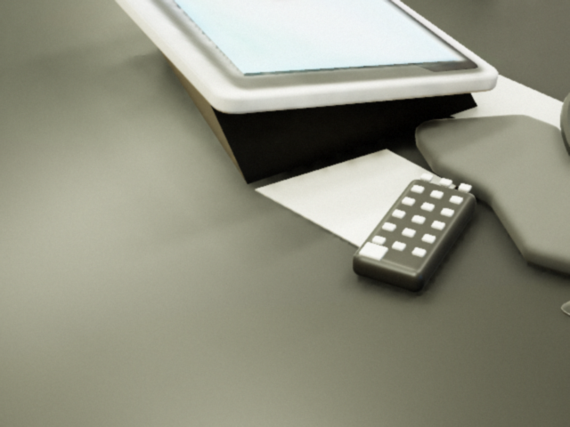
depth of the remote at [410, 265]: 657 millimetres
depth to the spot at pixel [50, 1]: 1008 millimetres
camera-to-spot at pixel [468, 320] distance: 640 millimetres
camera range to the spot at pixel [212, 292]: 674 millimetres
